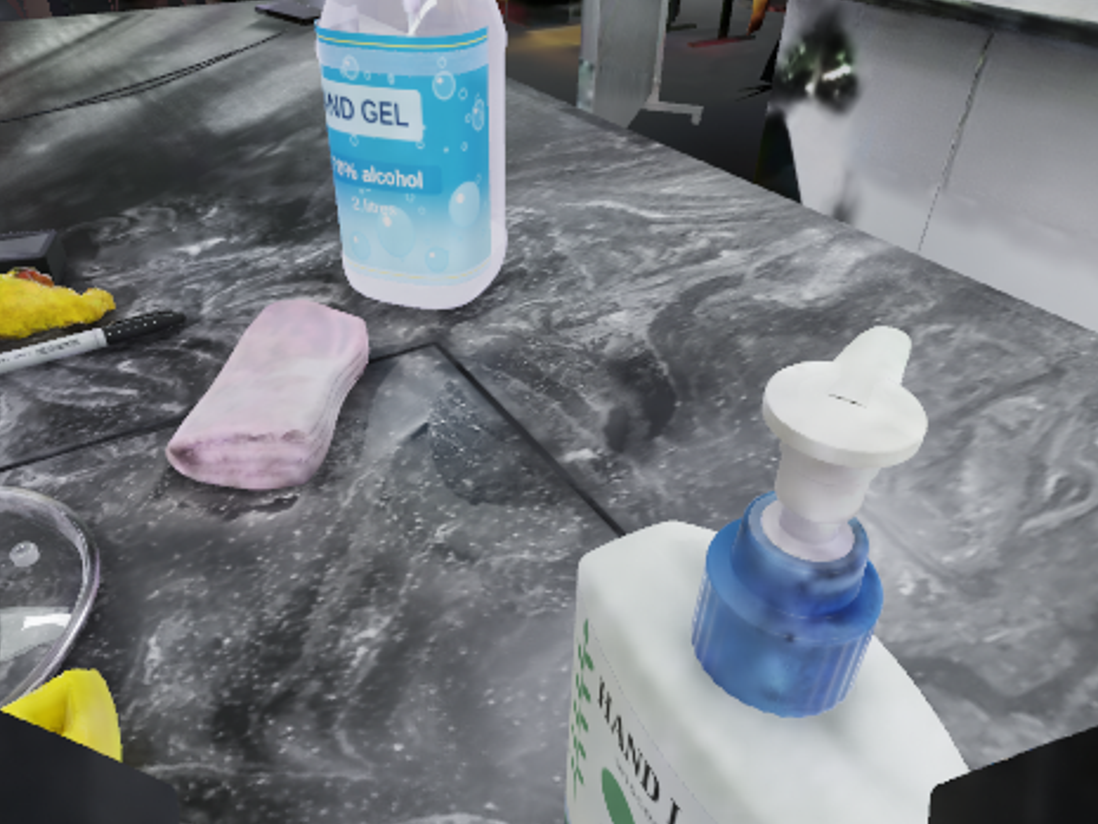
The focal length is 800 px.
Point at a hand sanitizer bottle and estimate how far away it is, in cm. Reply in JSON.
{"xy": [383, 1], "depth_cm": 45.2}
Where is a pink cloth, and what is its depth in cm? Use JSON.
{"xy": [291, 386], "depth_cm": 43.2}
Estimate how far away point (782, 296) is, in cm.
57.9
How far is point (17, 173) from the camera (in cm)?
77.6
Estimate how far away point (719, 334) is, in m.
0.54
